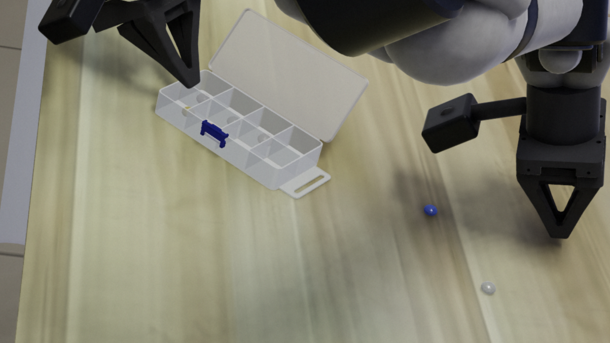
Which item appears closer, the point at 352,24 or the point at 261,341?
the point at 352,24

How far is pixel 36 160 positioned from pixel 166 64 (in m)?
0.146

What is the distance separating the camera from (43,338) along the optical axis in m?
0.871

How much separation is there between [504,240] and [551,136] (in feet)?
0.368

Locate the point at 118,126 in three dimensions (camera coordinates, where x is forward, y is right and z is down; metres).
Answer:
(1.086, -0.153, -0.037)

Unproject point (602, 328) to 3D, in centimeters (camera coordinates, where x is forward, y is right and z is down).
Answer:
(102.2, 23.1, 12.2)

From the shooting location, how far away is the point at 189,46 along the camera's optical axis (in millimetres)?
1115

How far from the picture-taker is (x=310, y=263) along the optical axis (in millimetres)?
1002

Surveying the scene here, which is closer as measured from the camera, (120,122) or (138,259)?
(138,259)

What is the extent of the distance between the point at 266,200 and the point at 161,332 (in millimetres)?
186

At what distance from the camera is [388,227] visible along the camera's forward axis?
1.063 metres

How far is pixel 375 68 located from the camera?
4.146 feet

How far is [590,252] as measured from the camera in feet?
3.614

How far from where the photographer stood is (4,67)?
8.039 ft

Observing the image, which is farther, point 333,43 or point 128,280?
point 128,280

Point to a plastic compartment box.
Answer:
[259, 67]

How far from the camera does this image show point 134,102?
1120 millimetres

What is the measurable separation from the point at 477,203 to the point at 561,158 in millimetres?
133
